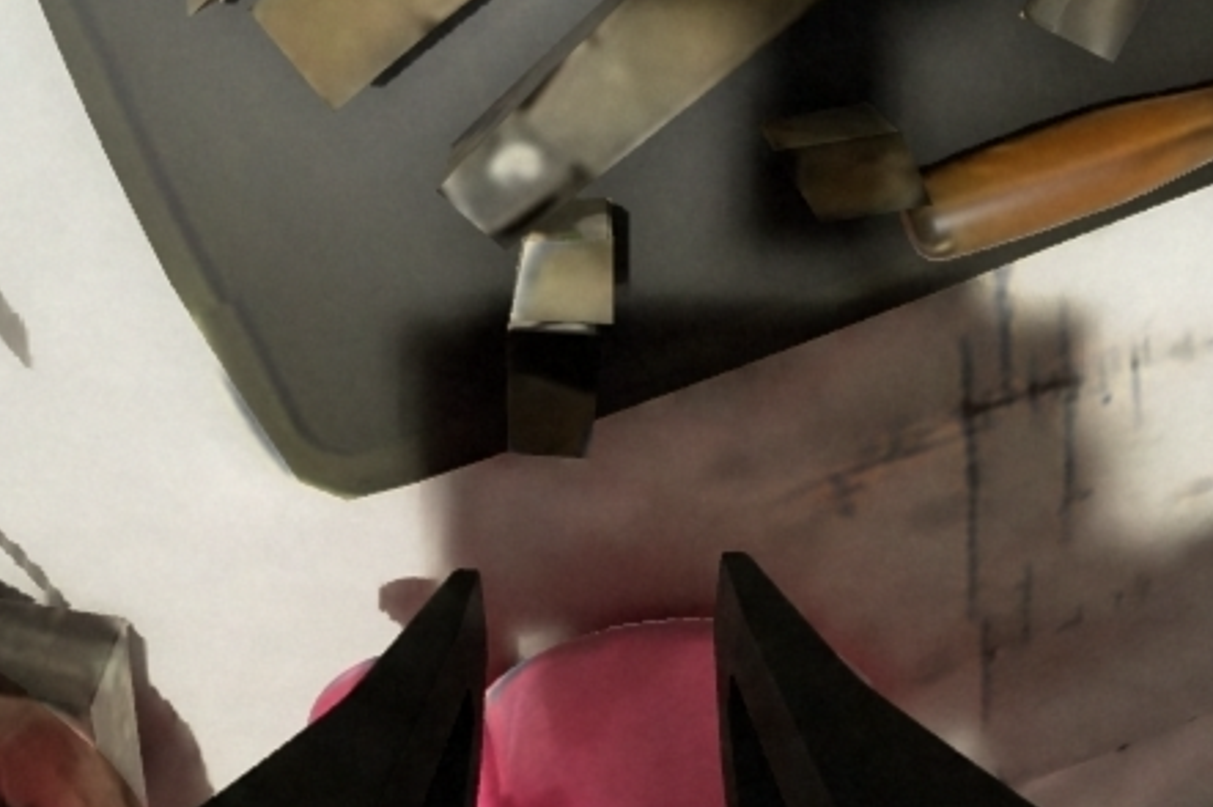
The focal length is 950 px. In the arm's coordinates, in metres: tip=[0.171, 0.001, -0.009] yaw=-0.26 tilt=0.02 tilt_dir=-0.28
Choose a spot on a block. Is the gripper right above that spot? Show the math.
Block: at (569, 382)
Going straight down, the gripper lands at: (595, 393)
Error right in the image ≈ -0.005 m
Error up in the image ≈ 0.009 m
Image right, in the arm's axes = (cos(yaw), sin(yaw)) = (cos(-0.26), sin(-0.26)) = (0.966, -0.257)
Image up, in the arm's axes = (-sin(yaw), cos(yaw)) = (0.257, 0.966)
Move = error right × image right + error up × image up = -0.005 × (0.966, -0.257) + 0.009 × (0.257, 0.966) = (-0.003, 0.010) m
Goal = tip + move = (0.171, 0.001) + (-0.003, 0.010) = (0.168, 0.011) m
Length of the move = √((-0.003)² + 0.010²) = 0.010 m
Lined up (within 0.02 m)? 0.010 < 0.02, so yes
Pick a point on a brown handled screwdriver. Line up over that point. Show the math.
Brown handled screwdriver: at (1030, 166)
Going straight down, the gripper lands at: (595, 393)
Error right in the image ≈ 0.061 m
Error up in the image ≈ 0.044 m
Image right, in the arm's axes = (cos(yaw), sin(yaw)) = (cos(-0.26), sin(-0.26)) = (0.966, -0.257)
Image up, in the arm's axes = (-sin(yaw), cos(yaw)) = (0.257, 0.966)
Move = error right × image right + error up × image up = 0.061 × (0.966, -0.257) + 0.044 × (0.257, 0.966) = (0.070, 0.027) m
Goal = tip + move = (0.171, 0.001) + (0.070, 0.027) = (0.241, 0.028) m
Length of the move = √(0.070² + 0.027²) = 0.075 m
Lined up already (within 0.02 m)? 0.075 ≥ 0.02, so no
